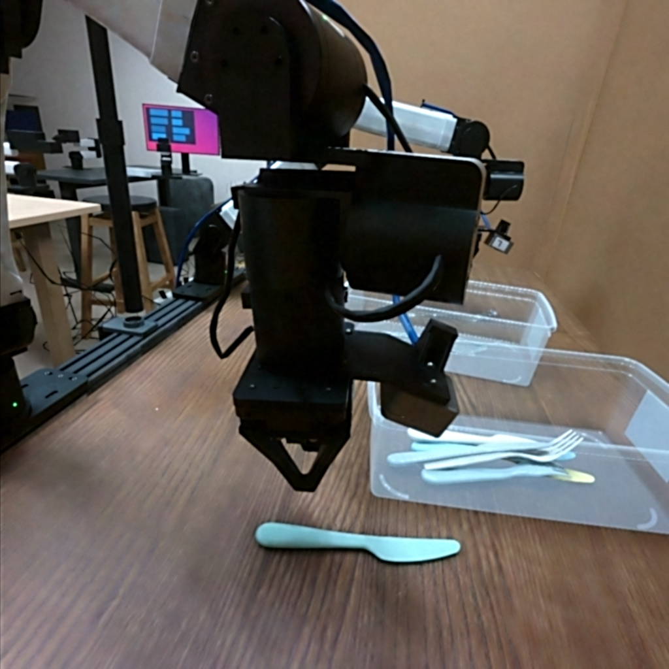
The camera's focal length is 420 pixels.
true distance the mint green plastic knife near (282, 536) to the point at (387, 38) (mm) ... 1244
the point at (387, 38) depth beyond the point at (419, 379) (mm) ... 878
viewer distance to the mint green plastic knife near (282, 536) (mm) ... 353
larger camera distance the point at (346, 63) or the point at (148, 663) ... point at (148, 663)
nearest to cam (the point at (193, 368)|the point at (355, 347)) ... point at (355, 347)
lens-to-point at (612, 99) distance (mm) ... 900
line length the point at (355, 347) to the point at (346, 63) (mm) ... 153
